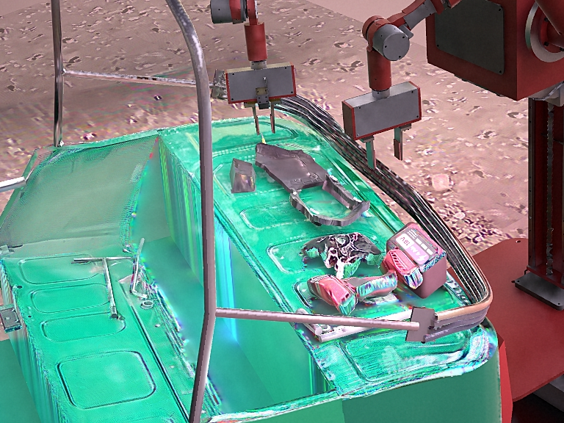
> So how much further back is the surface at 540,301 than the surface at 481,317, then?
1.1 metres.
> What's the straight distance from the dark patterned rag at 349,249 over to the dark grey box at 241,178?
0.4 metres.
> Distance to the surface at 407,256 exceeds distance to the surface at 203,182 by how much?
0.5 metres.
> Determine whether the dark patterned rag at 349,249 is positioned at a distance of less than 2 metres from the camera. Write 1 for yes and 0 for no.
0
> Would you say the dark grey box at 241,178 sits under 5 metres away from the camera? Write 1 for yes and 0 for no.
1
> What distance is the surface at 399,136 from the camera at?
3.1 metres.
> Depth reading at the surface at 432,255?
3.0 metres.
